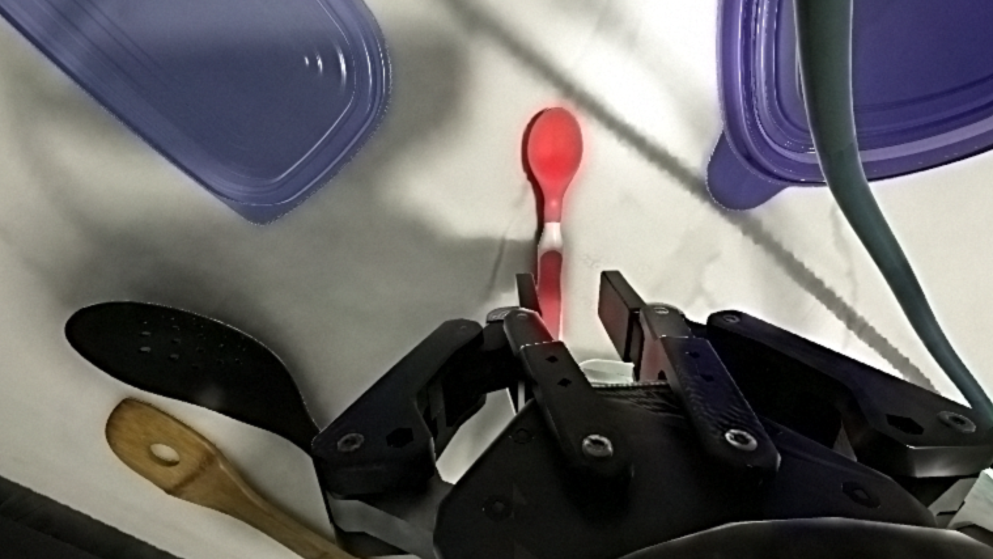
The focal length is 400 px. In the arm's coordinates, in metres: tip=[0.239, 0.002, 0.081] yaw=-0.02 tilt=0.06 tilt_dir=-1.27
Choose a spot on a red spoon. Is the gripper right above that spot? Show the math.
Red spoon: at (551, 140)
Spot straight below the gripper: (551, 258)
Offset right in the image ≈ 0.000 m
Offset up in the image ≈ 0.056 m
Image right, in the arm's axes = (cos(yaw), sin(yaw)) = (cos(-0.02), sin(-0.02)) = (1.000, -0.020)
Image up, in the arm's axes = (-sin(yaw), cos(yaw)) = (0.020, 1.000)
Move = offset right × image right + offset up × image up = 0.000 × (1.000, -0.020) + 0.056 × (0.020, 1.000) = (0.001, 0.056) m
New position = tip + move = (0.239, 0.002) + (0.001, 0.056) = (0.240, 0.058) m
Length of the move = √(0.001² + 0.056²) = 0.056 m
Lined up (within 0.02 m)? 0.056 ≥ 0.02, so no
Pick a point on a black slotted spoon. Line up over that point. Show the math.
Black slotted spoon: at (266, 405)
Spot straight below the gripper: (551, 258)
Offset right in the image ≈ -0.171 m
Offset up in the image ≈ -0.092 m
Image right, in the arm's axes = (cos(yaw), sin(yaw)) = (cos(-0.02), sin(-0.02)) = (1.000, -0.020)
Image up, in the arm's axes = (-sin(yaw), cos(yaw)) = (0.020, 1.000)
Move = offset right × image right + offset up × image up = -0.171 × (1.000, -0.020) + (-0.092) × (0.020, 1.000) = (-0.173, -0.089) m
New position = tip + move = (0.239, 0.002) + (-0.173, -0.089) = (0.066, -0.087) m
Length of the move = √((-0.173)² + (-0.089)²) = 0.195 m
Already lined up (within 0.02 m)? 0.195 ≥ 0.02, so no
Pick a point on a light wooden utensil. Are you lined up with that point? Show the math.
Light wooden utensil: at (131, 433)
Spot straight below the gripper: (551, 258)
Offset right in the image ≈ -0.267 m
Offset up in the image ≈ -0.115 m
Image right, in the arm's axes = (cos(yaw), sin(yaw)) = (cos(-0.02), sin(-0.02)) = (1.000, -0.020)
Image up, in the arm's axes = (-sin(yaw), cos(yaw)) = (0.020, 1.000)
Move = offset right × image right + offset up × image up = -0.267 × (1.000, -0.020) + (-0.115) × (0.020, 1.000) = (-0.269, -0.110) m
New position = tip + move = (0.239, 0.002) + (-0.269, -0.110) = (-0.030, -0.108) m
Length of the move = √((-0.269)² + (-0.110)²) = 0.291 m
Lined up (within 0.02 m)? 0.291 ≥ 0.02, so no
